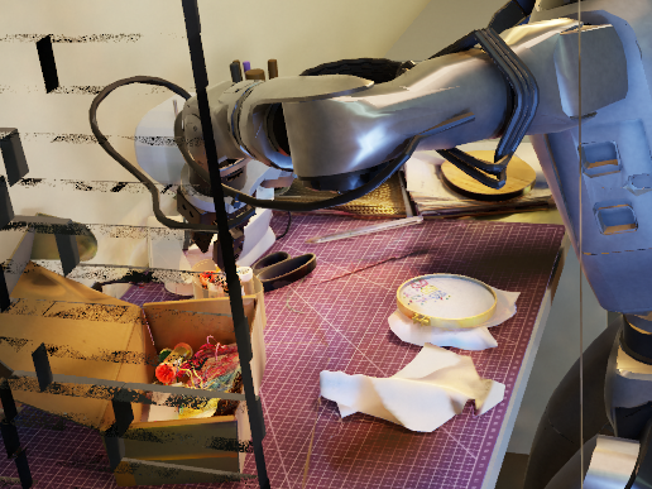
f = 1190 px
**Tell me how much more distant the black handled scissors at (264, 267) is than point (575, 466).**
The black handled scissors at (264, 267) is farther by 26.5 centimetres.

**Determine whether the embroidery hoop at (444, 296) is positioned at a distance of less than 70 centimetres from the camera.**
no

**Distance of point (339, 202) from the lens?**
Looks like 78.2 centimetres.

**In three-dimensional space, how far apart are point (532, 252) and the black handled scissors at (264, 267)?**
Roughly 29.5 centimetres.

**I want to know how far point (504, 303) is from the camera.**
Roughly 119.6 centimetres.

**Report the depth value at point (383, 325).**
That's 119.1 centimetres.

**Estimate depth: point (532, 252).**
Roughly 129.7 centimetres from the viewpoint.

